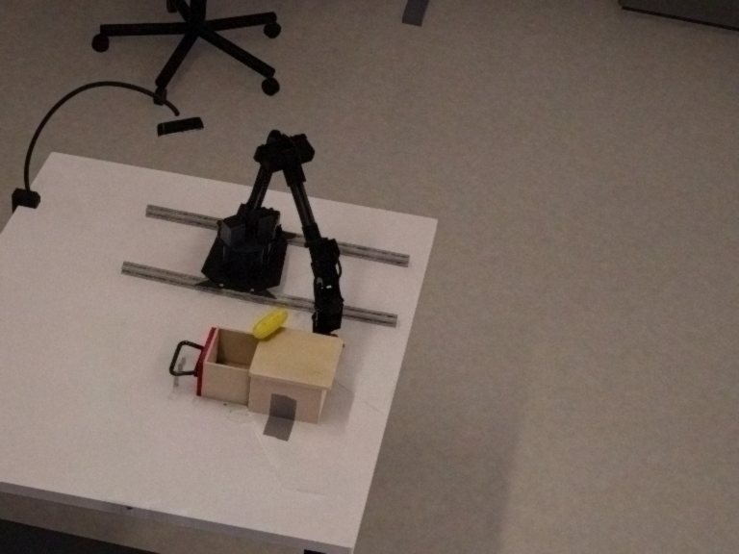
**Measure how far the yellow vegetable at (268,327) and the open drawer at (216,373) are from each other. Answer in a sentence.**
I'd say 0.13 m.

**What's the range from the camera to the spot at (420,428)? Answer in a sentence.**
It's roughly 4.30 m from the lens.

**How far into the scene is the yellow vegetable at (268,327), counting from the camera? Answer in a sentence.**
It's 3.21 m away.

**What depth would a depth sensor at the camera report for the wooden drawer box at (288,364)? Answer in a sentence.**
I'd estimate 3.18 m.

